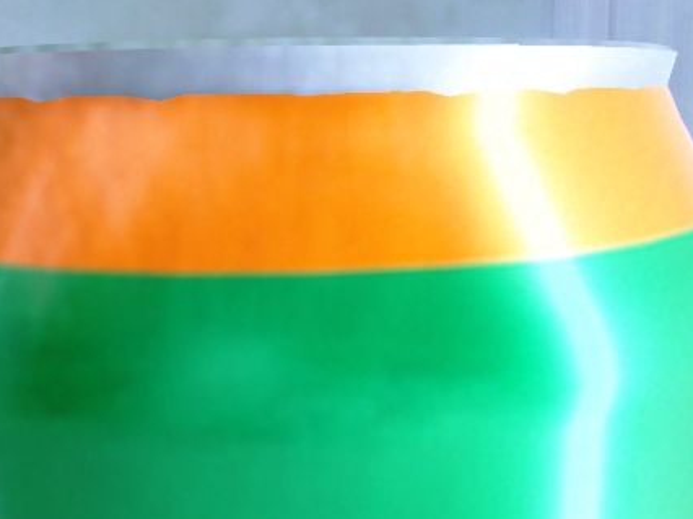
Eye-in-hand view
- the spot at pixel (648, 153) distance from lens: 2 inches
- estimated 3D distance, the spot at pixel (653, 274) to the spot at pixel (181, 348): 1 inch
